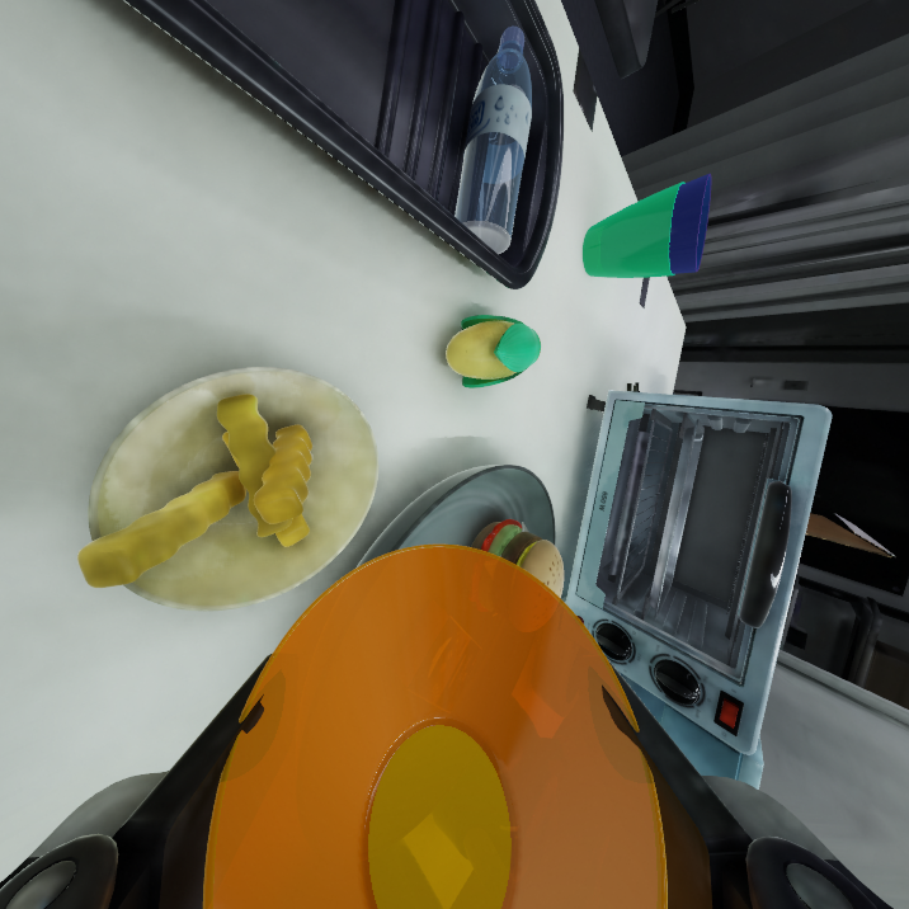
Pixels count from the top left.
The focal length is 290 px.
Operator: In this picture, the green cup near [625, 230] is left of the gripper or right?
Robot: Should be right.
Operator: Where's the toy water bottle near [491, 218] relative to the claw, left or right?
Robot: Right, I think.
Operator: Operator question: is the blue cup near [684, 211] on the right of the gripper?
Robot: Yes
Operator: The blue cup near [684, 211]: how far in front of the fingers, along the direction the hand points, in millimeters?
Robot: 138 mm along the approach axis.
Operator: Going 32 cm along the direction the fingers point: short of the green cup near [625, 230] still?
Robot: No
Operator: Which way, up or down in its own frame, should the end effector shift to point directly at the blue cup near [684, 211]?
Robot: It's up in the gripper's frame.
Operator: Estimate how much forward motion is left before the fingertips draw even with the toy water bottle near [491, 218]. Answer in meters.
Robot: It's 0.058 m.
